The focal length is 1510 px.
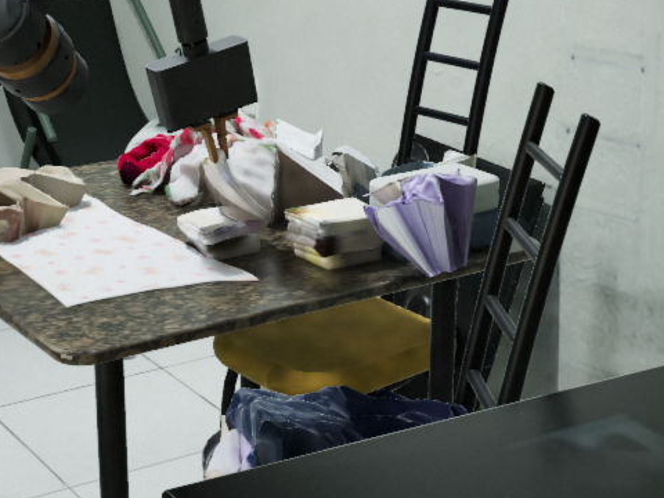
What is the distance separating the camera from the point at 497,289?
1.764 meters

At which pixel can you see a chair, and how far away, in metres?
[548, 260], 1.581 metres

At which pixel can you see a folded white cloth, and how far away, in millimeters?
[335,246], 2052 millimeters

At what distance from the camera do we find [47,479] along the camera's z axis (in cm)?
314.3

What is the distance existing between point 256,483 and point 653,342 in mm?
1762

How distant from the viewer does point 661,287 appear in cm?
279.1

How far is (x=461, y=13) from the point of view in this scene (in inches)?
123.75

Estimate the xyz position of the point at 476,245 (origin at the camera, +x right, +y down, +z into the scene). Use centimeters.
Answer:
(20.6, -0.5, 215.8)

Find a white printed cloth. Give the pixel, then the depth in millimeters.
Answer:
(150, 260), 2094 millimeters

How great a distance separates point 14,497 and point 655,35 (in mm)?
1554

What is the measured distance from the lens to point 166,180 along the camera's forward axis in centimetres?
242.0

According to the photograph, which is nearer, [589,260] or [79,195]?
[79,195]

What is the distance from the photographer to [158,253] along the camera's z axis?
2122mm

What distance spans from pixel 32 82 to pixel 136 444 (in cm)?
173.4

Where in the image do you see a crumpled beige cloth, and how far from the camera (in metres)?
[46,202], 2.223 metres

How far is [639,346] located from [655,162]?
361 mm

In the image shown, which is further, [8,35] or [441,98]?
[441,98]

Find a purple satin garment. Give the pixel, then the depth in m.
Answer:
(419,206), 2.024 m

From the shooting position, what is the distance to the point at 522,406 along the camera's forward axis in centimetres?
134.7

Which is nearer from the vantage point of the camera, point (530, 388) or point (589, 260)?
point (589, 260)

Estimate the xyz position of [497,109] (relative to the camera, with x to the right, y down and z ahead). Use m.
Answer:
(0.339, -0.285, 3.100)

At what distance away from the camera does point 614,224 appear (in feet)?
9.407
